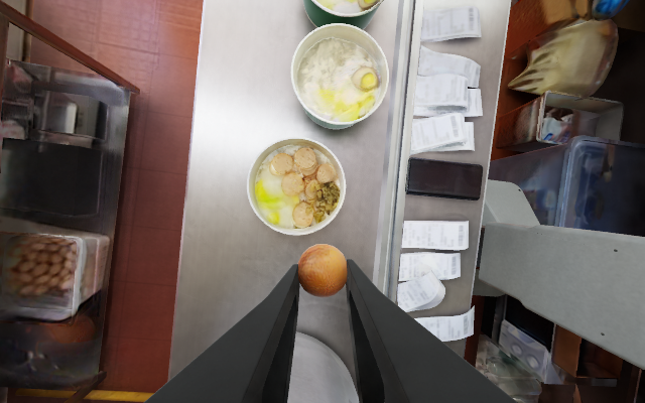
Need to know the nearer one: the fish ball seen at 326,269 or the curled ticket seen at 420,267.
The fish ball.
What's the z-distance of the metal rail seen at 401,84 from the camera?
40.9cm.
Is the white order ticket seen at 460,21 at less than 80cm from the camera? (yes/no)
Yes.
At what distance from the camera does the black phone seen at 456,182 appear?
43.7cm.
